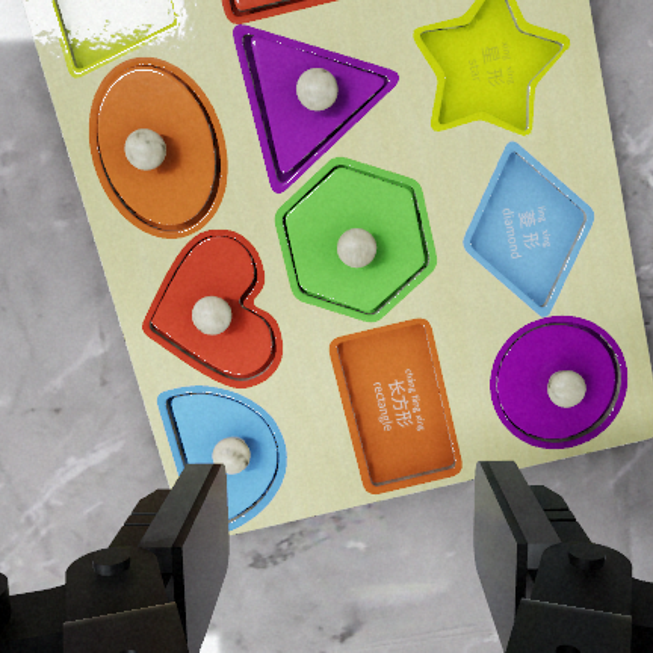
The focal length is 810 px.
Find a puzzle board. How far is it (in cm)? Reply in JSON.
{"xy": [436, 123], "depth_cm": 27.3}
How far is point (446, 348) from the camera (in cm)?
28.9
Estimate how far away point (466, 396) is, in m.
0.292
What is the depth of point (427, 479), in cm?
29.8
